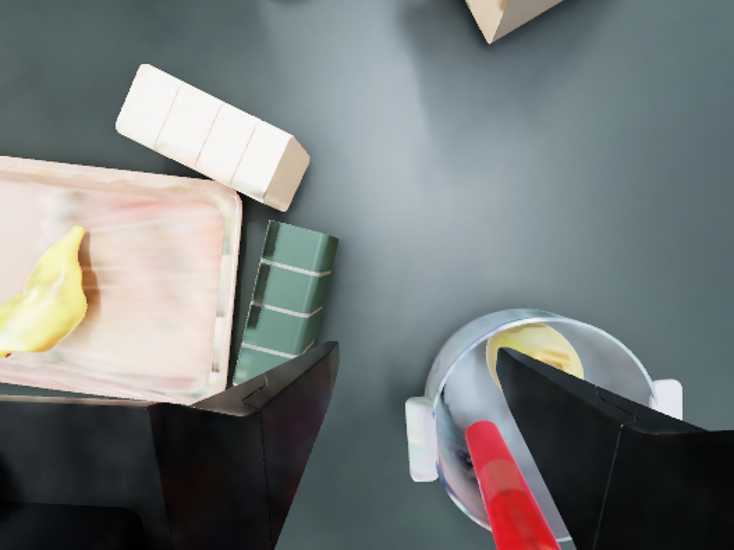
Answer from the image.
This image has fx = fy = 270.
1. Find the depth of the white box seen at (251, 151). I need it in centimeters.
15.4
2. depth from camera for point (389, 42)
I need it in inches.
7.0
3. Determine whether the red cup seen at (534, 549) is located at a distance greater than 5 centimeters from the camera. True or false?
true
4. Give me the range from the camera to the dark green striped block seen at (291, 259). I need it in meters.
0.155
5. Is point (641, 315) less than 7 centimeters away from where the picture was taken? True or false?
false
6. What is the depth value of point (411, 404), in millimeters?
137
